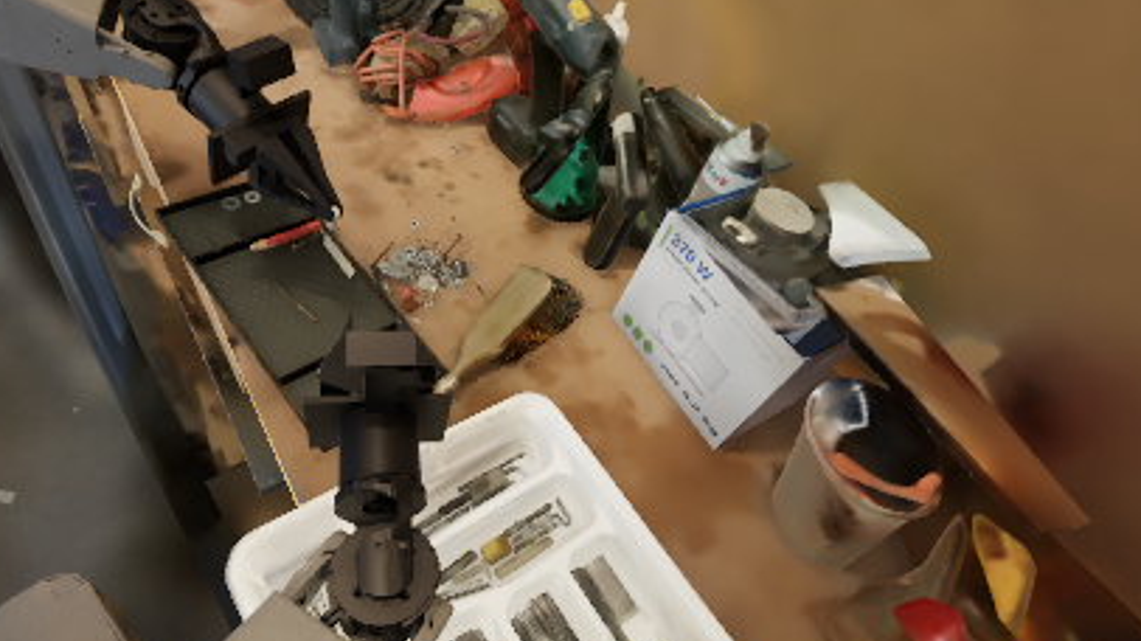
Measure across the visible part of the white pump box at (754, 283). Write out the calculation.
True size ≈ 29.0 cm
Opposite edges: (656, 373), (859, 189)
Size in the image = √((859 - 656)² + (373 - 189)²) = 274 px
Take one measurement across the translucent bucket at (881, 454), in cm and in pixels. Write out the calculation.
True size ≈ 14.1 cm
Opposite edges: (806, 405), (887, 534)
Size in the image = √((887 - 806)² + (534 - 405)²) = 152 px
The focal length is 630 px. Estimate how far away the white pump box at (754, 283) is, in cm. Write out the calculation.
Distance = focal length · true size / size in the image = 630 · 29.0 / 274 = 66.7 cm
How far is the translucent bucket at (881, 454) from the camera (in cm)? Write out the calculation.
Distance = focal length · true size / size in the image = 630 · 14.1 / 152 = 58.4 cm
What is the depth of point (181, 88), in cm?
54.5
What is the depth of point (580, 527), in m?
0.622
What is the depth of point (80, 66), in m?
0.536
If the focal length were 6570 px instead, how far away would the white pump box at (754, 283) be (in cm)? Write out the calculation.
Distance = focal length · true size / size in the image = 6570 · 29.0 / 274 = 695.4 cm
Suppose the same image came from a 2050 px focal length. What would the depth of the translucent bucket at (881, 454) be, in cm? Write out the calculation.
Distance = focal length · true size / size in the image = 2050 · 14.1 / 152 = 190.2 cm
